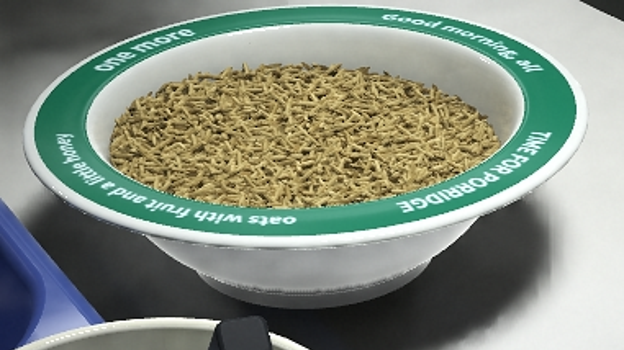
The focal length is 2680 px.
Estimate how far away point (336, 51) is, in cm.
85.1
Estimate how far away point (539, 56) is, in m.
0.825
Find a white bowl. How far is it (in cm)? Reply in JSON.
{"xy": [510, 90], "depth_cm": 80.8}
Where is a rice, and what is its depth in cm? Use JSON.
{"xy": [403, 102], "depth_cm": 83.2}
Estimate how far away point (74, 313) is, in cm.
68.7
